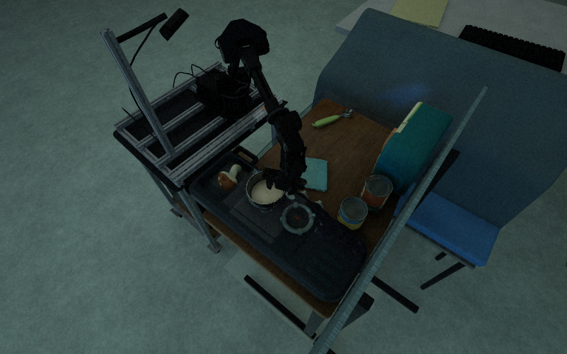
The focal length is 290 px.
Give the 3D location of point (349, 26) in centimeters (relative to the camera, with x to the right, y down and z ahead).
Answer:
(27.8, -63.6, 120.7)

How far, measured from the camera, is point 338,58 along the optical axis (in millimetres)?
1043

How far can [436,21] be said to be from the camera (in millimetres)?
1204

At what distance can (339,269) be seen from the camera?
2.073 feet

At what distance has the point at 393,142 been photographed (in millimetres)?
688

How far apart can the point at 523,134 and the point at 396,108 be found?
356 millimetres

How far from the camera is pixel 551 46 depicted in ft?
3.640

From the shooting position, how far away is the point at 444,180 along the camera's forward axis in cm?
97.0

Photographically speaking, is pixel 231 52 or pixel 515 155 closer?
pixel 231 52

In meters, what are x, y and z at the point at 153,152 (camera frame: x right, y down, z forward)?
(-0.422, -0.080, 0.927)

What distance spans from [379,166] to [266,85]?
35.3cm

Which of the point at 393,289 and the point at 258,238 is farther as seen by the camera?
the point at 393,289

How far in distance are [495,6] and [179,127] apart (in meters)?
1.466

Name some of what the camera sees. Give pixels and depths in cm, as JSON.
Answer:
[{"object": "mushroom toy", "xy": [229, 178], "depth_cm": 76.0}, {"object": "tomato sauce can", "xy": [371, 205], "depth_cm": 73.0}]

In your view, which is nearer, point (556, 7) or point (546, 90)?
point (546, 90)

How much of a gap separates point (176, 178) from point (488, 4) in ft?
5.043

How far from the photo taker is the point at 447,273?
1.088m

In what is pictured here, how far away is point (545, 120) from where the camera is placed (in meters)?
0.804
